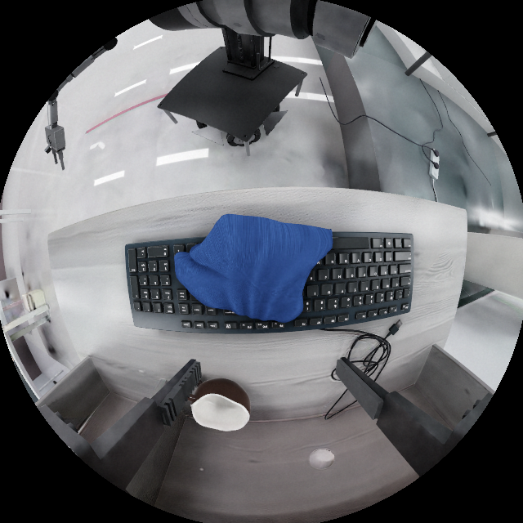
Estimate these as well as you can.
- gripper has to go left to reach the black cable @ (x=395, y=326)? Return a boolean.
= false
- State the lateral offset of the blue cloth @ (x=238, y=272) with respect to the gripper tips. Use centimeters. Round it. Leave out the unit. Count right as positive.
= -3
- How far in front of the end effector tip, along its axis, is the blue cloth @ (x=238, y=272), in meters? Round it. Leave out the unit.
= 0.10
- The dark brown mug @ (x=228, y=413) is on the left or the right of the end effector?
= left
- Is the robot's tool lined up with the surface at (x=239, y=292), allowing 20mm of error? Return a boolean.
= false
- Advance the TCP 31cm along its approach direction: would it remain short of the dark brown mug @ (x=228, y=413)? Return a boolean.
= false
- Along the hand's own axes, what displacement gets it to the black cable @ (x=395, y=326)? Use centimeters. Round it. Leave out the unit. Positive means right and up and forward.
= 23, -3, 15
